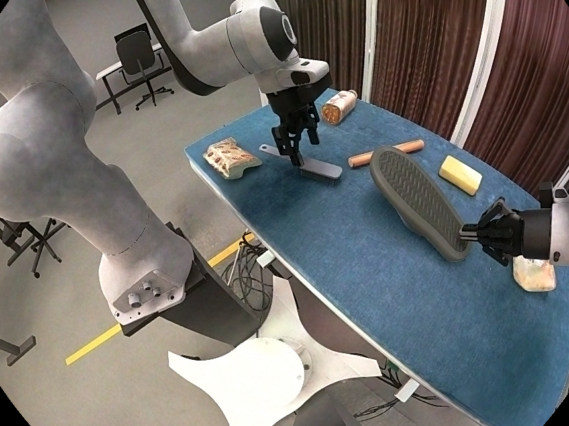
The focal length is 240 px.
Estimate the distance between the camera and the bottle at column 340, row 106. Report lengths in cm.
Its depth is about 62.5 centimeters.
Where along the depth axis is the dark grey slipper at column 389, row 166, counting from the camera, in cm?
I'd estimate 40.4 centimeters.
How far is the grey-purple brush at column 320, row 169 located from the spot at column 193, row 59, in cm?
They're about 34.4 centimeters apart.
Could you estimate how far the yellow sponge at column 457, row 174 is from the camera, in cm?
Looks like 45.6 centimeters.
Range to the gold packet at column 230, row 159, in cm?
Somewhere near 54.2 centimeters.
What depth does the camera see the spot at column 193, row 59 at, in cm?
That's 24.9 centimeters.
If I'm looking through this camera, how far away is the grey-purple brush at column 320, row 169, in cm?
50.7 centimeters, roughly.
